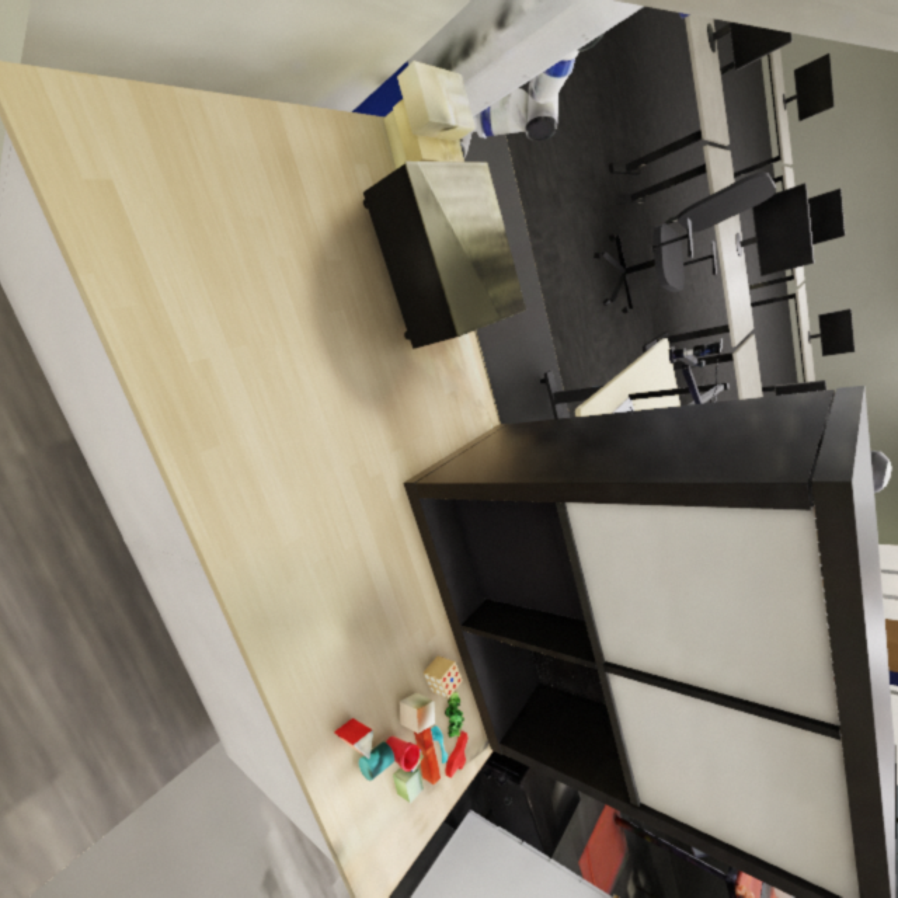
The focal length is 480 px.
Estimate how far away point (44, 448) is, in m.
1.312
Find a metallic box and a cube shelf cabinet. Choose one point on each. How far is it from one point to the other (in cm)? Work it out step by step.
Metallic box: pixel (472, 300), depth: about 100.5 cm
Cube shelf cabinet: pixel (779, 675), depth: about 68.8 cm
Difference across the image: about 75.9 cm
Depth difference = 100.5 - 68.8 = 31.7 cm
Distance = sqrt(difference across the image^2 + depth difference^2) = sqrt(75.9^2 + 31.7^2) = 82.3 cm
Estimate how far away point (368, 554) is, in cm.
101.3
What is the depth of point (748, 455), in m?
0.688
